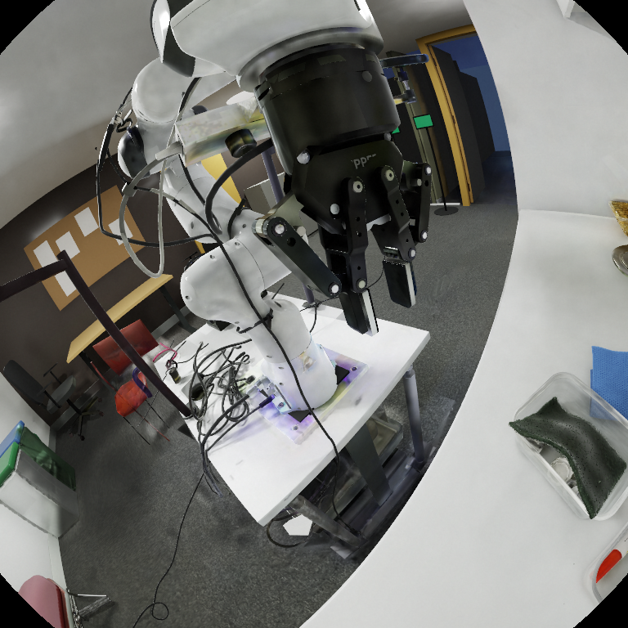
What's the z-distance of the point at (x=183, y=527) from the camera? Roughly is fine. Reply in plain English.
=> The depth of the point at (x=183, y=527) is 1.11 m.
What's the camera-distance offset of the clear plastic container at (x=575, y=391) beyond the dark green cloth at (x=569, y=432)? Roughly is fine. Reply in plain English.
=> The distance from the camera to the clear plastic container at (x=575, y=391) exceeds that to the dark green cloth at (x=569, y=432) by 0.04 m.
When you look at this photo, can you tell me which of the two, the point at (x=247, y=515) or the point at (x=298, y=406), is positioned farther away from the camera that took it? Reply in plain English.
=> Between the point at (x=298, y=406) and the point at (x=247, y=515), the one that lies farther from the camera is the point at (x=247, y=515).
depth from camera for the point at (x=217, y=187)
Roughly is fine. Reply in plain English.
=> From the lens, the point at (x=217, y=187) is about 0.16 m away.
